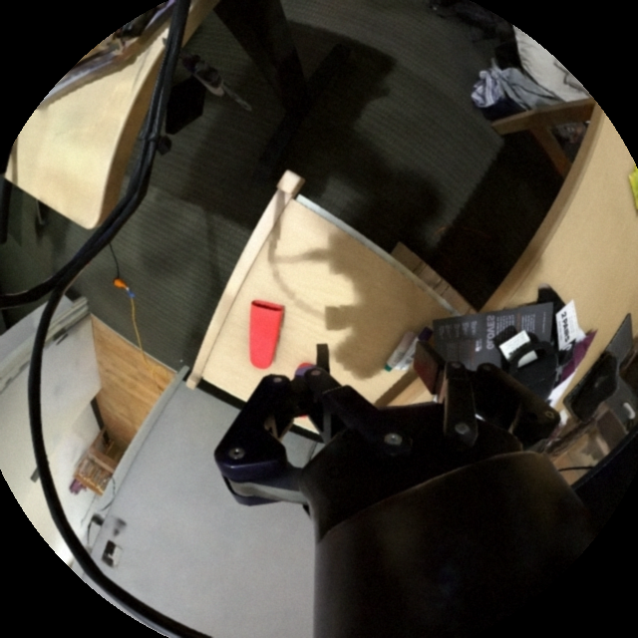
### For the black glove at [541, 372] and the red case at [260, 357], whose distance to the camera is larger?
The red case.

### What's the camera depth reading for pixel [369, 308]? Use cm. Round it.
31 cm.

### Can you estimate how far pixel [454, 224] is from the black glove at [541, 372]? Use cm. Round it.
87 cm.

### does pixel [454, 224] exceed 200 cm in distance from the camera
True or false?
False.

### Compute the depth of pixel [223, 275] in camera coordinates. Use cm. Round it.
103 cm.

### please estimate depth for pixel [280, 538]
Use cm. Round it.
80 cm.

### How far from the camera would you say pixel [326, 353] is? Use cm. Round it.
14 cm.

